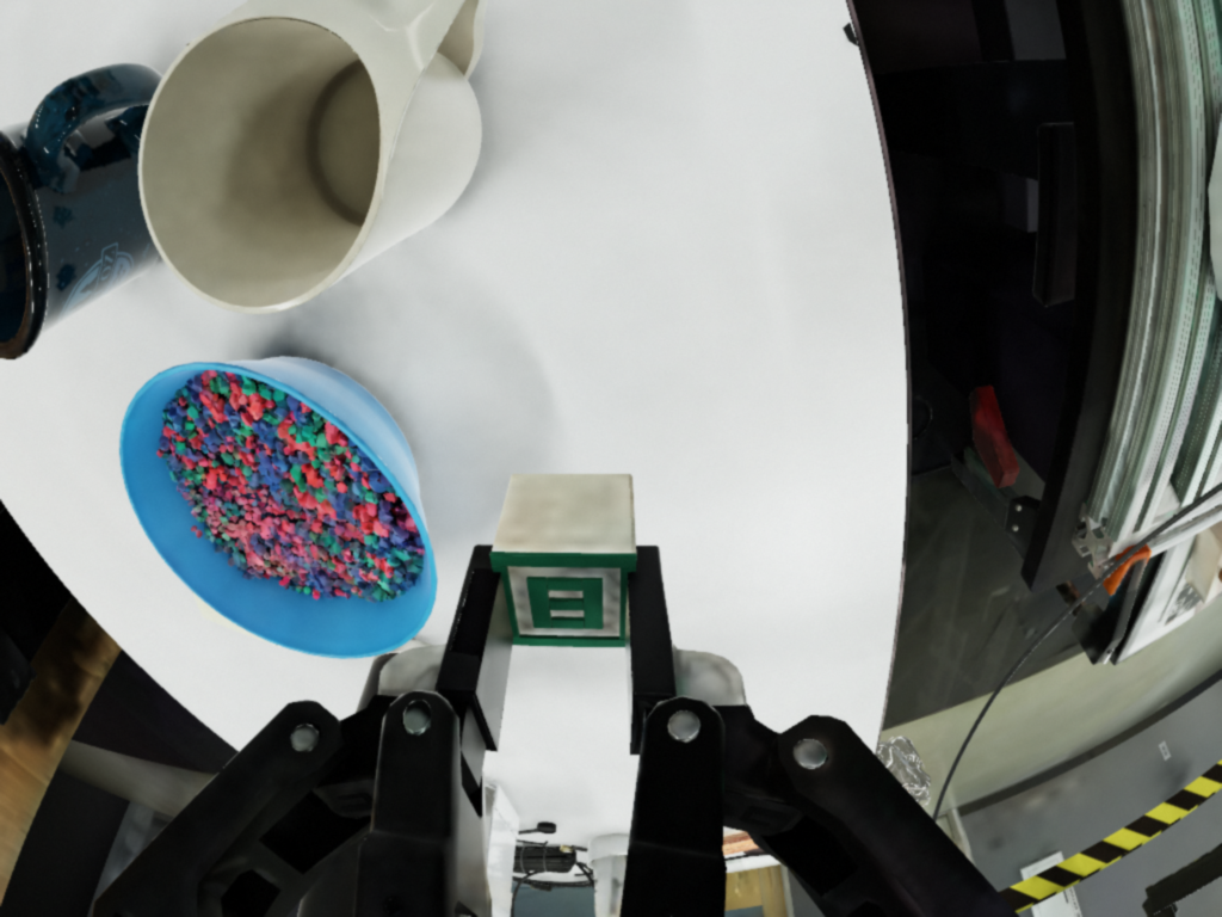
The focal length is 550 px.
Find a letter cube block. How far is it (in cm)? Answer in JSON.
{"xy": [544, 557], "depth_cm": 10.2}
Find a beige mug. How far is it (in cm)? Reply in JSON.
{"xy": [248, 205], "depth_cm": 14.5}
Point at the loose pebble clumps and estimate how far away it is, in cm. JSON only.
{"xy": [185, 426], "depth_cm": 20.4}
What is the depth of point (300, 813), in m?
0.072
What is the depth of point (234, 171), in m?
0.134
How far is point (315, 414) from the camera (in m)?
0.197
